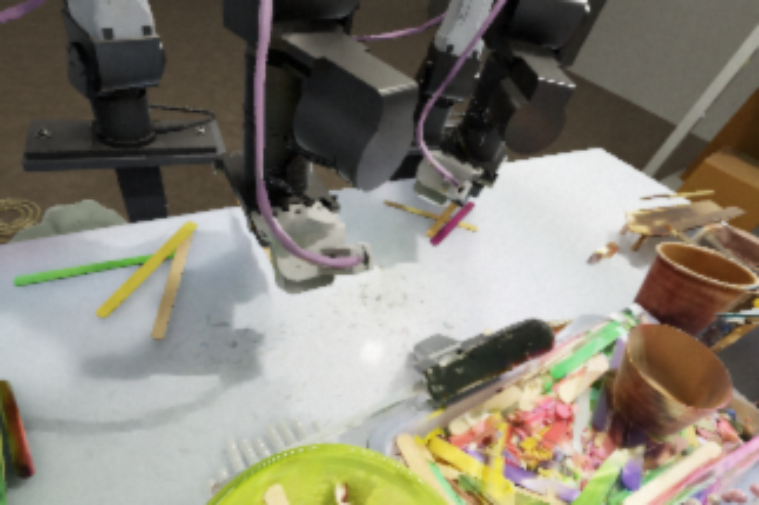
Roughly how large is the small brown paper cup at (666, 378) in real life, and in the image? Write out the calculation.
Actual span ≈ 8.1 cm
Edges: (628, 417), (702, 344)
Apparent span = √((702 - 628)² + (417 - 344)²) = 104 px
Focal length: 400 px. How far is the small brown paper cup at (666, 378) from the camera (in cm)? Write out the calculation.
Distance from the camera = focal length · actual span / apparent span = 400 · 8.1 / 104 = 31.2 cm
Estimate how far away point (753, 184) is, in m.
1.062
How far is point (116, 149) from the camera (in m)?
0.494
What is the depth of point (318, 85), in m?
0.247
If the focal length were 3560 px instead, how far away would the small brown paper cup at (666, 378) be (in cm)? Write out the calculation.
Distance from the camera = focal length · actual span / apparent span = 3560 · 8.1 / 104 = 277.3 cm
